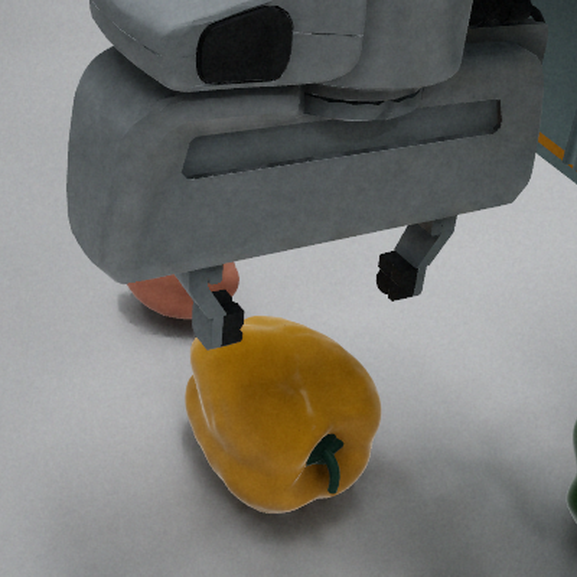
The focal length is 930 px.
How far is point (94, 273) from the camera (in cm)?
57.2
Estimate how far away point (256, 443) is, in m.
0.391
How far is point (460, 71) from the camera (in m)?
0.365
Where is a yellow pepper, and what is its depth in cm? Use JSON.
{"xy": [286, 398], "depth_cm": 39.1}
